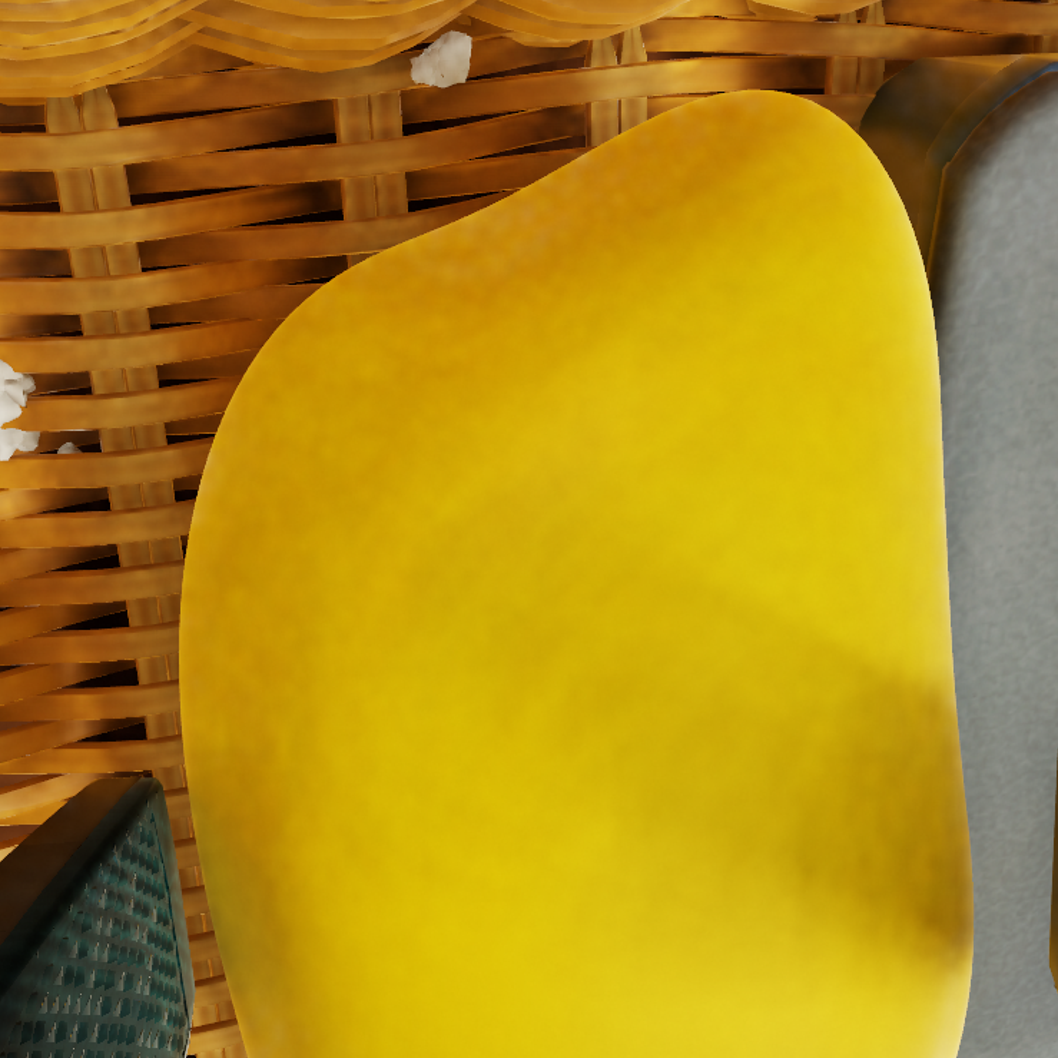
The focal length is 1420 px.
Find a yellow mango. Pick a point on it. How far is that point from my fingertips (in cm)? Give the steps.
Where the fingertips would meet: at (596, 869), depth ≈ 11.3 cm
Yellow mango: at (642, 553), depth ≈ 8.4 cm
Forward = object depth - fingertip depth = 8.4 - 11.3 = -2.9 cm
Right of the fingertips ≈ -0.1 cm
Down from the fingertips ≈ -2.7 cm
Total distance = √(forward² + right² + down²) = √((-2.9)² + (-0.1)² + (-2.7)²) = 4.0 cm
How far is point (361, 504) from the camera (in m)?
0.088
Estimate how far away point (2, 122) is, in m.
0.113
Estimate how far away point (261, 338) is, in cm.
12.4
